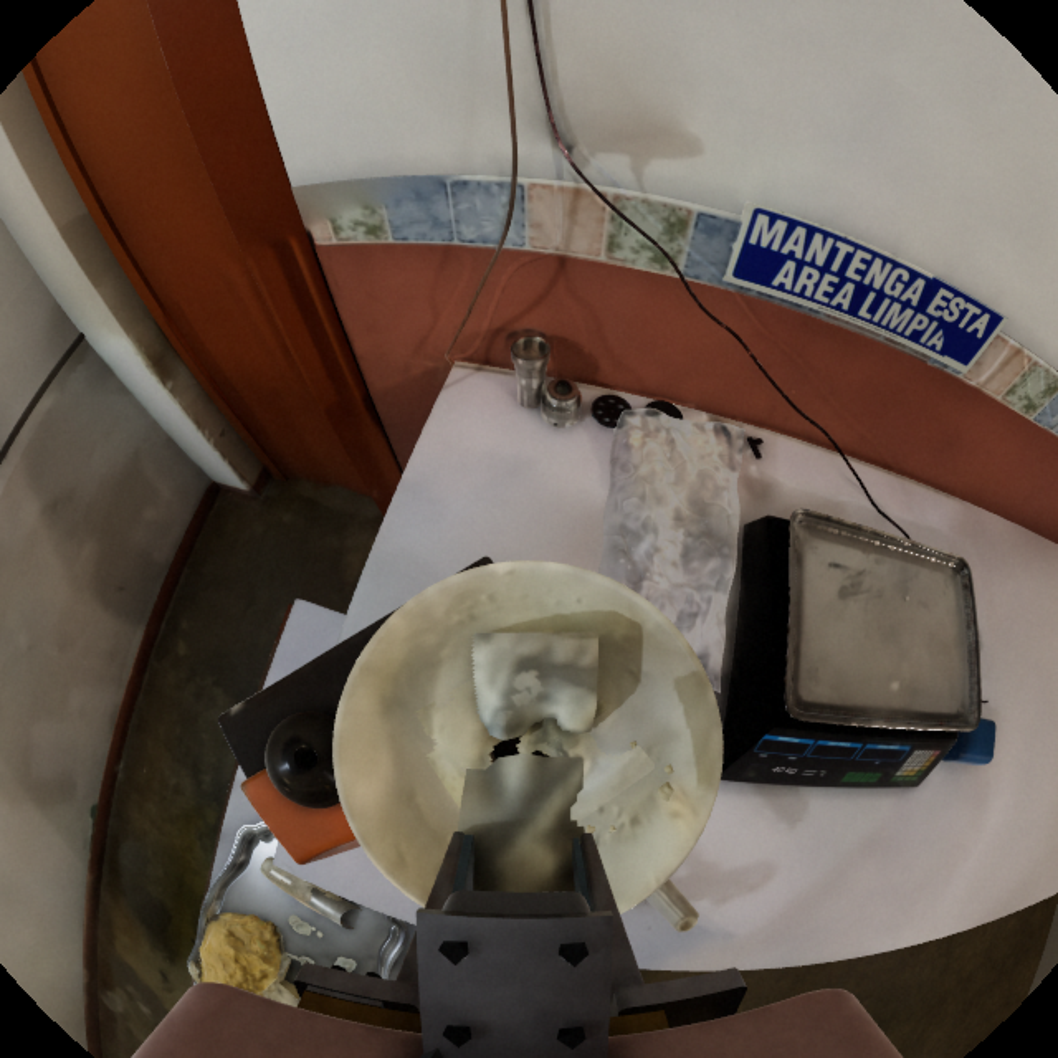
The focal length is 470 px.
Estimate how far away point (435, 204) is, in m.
0.494
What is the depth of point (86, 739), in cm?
104.0
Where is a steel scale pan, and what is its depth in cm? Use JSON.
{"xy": [908, 600], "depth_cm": 44.7}
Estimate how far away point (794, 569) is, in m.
0.451
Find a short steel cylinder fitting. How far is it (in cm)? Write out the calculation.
Location: (554, 397)
Endpoints: (561, 378), (561, 428)
Size in the image = 428 − 378 = 50 px
Real size ≈ 7.2 cm
Depth = focal length × real size / size in the image = 470 × 7.2 / 50 = 67.7 cm
